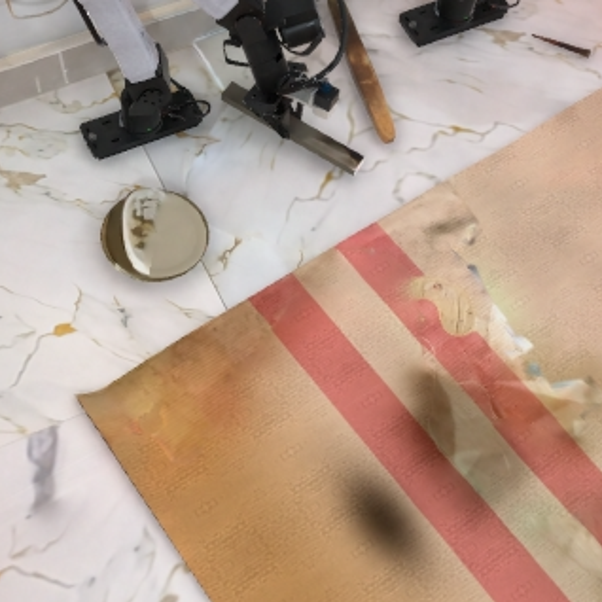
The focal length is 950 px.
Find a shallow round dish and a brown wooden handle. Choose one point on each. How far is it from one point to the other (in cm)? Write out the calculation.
Shallow round dish: at (165, 233), depth: about 147.5 cm
Brown wooden handle: at (358, 74), depth: about 164.5 cm
Difference in the image plane: about 43.6 cm
Depth difference = 164.5 - 147.5 = 17.0 cm
Straight-line distance = sqrt(difference in the image plane^2 + depth difference^2) = sqrt(43.6^2 + 17.0^2) = 46.8 cm
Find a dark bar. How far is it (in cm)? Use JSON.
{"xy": [303, 139], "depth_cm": 157.3}
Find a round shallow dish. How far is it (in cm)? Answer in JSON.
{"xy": [114, 214], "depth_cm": 150.6}
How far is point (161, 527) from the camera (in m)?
1.335
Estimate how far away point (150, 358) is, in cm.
143.7
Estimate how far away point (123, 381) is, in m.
1.421
